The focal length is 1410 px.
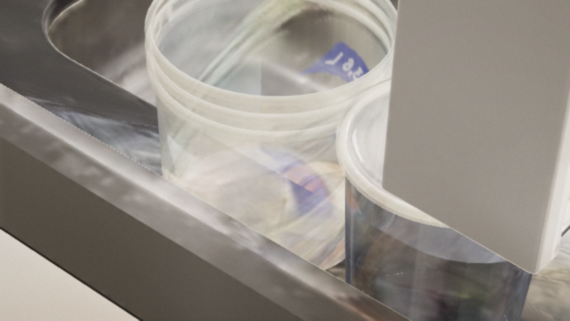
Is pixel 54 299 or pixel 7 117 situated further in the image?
pixel 54 299

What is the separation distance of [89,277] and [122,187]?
0.305ft

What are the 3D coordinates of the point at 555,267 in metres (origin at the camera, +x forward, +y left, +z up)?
(1.061, -0.204, -0.080)

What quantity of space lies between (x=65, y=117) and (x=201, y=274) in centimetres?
30.9

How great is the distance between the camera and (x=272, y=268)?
3.001 ft

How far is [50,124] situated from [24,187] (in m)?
0.050

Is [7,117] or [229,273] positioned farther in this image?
[7,117]

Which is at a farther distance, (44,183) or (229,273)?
(44,183)

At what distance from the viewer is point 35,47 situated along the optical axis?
126.4 centimetres

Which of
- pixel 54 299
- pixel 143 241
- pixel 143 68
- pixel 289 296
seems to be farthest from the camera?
pixel 54 299

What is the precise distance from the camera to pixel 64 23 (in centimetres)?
135.5

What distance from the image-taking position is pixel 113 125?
1180mm

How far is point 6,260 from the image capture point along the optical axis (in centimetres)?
232.3

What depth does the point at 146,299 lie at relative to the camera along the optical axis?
0.993 meters

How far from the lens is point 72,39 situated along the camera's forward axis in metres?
1.372

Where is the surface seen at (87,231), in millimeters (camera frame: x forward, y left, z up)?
(1000, 141, -50)

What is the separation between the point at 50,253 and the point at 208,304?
0.549 feet

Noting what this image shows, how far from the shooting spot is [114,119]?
1.186 metres

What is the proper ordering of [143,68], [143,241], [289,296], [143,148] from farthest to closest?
[143,68] > [143,148] > [143,241] > [289,296]

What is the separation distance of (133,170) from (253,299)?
145mm

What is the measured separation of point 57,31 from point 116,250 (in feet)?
1.365

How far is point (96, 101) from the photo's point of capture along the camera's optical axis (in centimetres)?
120.5

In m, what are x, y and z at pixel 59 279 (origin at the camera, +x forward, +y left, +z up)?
(2.292, 0.367, -0.193)
